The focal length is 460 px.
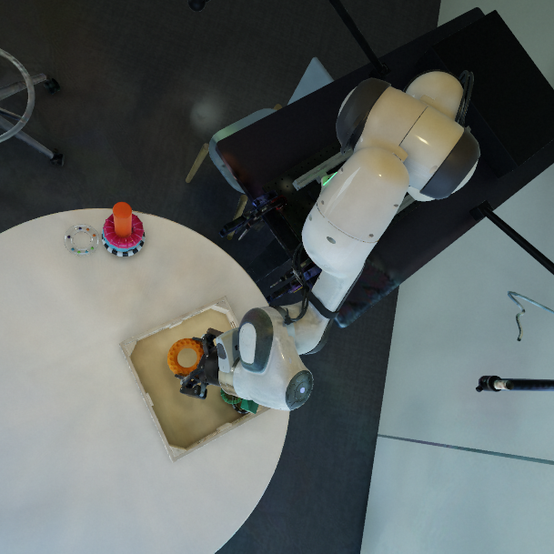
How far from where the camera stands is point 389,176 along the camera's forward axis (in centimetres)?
62.1

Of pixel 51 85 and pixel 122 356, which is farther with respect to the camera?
pixel 51 85

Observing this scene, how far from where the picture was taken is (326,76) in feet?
5.95

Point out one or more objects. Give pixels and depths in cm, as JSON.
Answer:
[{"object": "orange ring toss post", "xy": [123, 214], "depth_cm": 99.5}, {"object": "pink ring", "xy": [117, 241], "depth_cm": 109.1}, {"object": "clear ring", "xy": [84, 226], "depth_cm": 113.2}]

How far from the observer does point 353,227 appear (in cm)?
64.9

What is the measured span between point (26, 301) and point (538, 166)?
5.538 feet

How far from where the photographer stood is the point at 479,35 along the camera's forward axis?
1.59 metres

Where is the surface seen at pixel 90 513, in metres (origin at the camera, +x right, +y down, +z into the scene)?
(-0.419, 0.530, 1.009)

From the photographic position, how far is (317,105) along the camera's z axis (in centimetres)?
142.7

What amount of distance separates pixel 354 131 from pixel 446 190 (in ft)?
0.52

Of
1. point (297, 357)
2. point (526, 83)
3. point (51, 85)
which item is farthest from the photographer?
point (51, 85)

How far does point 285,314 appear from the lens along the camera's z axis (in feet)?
2.67

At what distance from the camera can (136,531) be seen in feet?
3.37

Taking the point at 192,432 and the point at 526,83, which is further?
the point at 526,83

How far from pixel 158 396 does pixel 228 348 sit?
0.36 metres

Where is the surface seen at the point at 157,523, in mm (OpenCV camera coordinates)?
(-276, 569, 1045)

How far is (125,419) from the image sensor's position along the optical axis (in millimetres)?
1077

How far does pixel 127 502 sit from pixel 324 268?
2.453 feet
